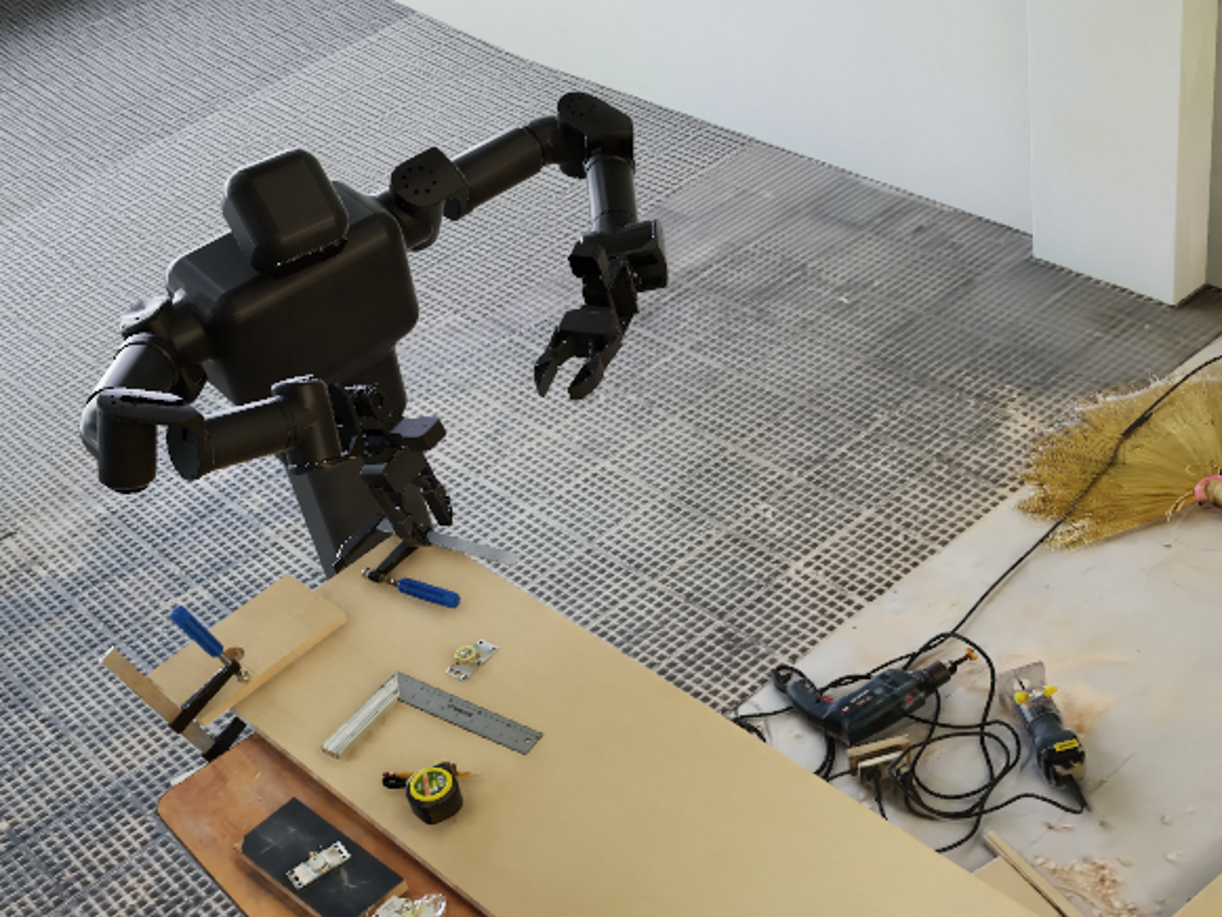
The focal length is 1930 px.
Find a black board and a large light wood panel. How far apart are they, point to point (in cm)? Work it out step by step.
Black board: pixel (333, 894), depth: about 239.6 cm
Large light wood panel: pixel (663, 892), depth: about 232.1 cm
Gap in the image plane: about 41.0 cm
Depth gap = 239.6 - 232.1 = 7.5 cm
Straight-line distance = sqrt(gap in the image plane^2 + depth gap^2) = sqrt(41.0^2 + 7.5^2) = 41.7 cm
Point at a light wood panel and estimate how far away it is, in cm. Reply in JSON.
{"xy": [274, 621], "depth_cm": 277.7}
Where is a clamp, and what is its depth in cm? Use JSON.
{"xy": [394, 558], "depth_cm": 284.2}
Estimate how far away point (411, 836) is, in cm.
245.0
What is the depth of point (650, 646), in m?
3.83
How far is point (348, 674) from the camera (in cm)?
269.5
